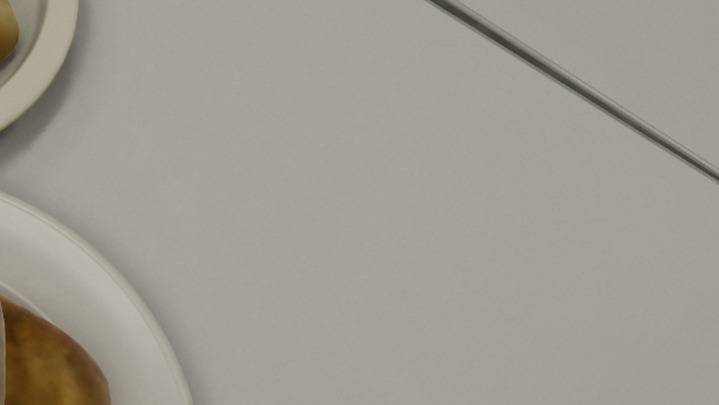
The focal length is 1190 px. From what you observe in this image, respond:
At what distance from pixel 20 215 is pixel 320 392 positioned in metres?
0.107

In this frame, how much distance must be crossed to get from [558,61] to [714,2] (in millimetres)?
90

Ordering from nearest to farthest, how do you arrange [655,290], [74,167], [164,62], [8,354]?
[8,354]
[74,167]
[164,62]
[655,290]

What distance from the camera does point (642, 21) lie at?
496 millimetres

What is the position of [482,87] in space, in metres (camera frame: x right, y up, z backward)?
(0.046, 0.043, -0.452)

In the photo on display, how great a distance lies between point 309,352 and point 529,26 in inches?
6.74

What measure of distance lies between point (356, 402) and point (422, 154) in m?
0.099

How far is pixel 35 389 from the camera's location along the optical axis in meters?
0.309

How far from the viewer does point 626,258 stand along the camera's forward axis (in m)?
0.439

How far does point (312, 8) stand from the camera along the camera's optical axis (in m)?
0.441

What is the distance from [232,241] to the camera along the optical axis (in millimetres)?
387

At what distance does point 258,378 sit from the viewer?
36.8cm

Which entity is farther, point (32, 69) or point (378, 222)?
point (378, 222)

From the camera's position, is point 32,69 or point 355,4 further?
point 355,4

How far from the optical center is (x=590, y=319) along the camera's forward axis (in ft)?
1.382

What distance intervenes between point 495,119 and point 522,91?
0.062 ft

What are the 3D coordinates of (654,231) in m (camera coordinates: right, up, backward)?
(0.109, -0.011, -0.449)

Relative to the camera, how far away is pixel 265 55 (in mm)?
424

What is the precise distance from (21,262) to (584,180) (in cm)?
21.0

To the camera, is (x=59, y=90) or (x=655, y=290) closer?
(x=59, y=90)

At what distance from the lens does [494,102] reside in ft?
1.478

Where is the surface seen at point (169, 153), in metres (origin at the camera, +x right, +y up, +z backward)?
(-0.063, 0.016, -0.393)

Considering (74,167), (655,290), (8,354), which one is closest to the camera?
(8,354)
